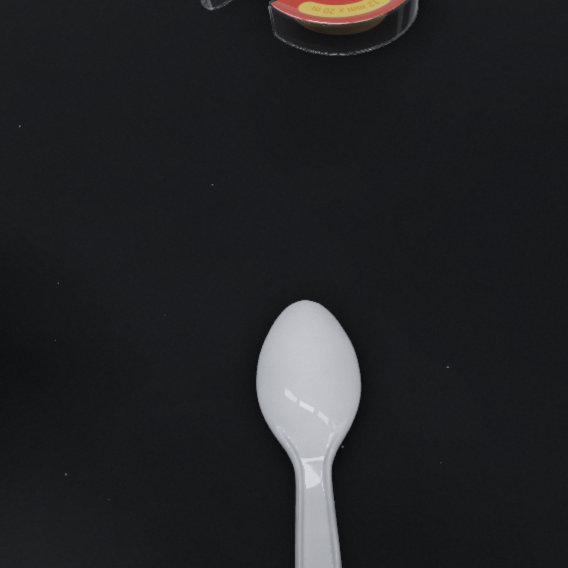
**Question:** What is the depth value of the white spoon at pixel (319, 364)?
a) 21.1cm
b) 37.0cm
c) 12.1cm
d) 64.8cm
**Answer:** a) 21.1cm

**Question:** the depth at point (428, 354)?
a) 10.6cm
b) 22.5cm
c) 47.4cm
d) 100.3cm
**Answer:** b) 22.5cm

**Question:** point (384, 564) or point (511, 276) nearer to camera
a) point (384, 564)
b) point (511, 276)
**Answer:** a) point (384, 564)

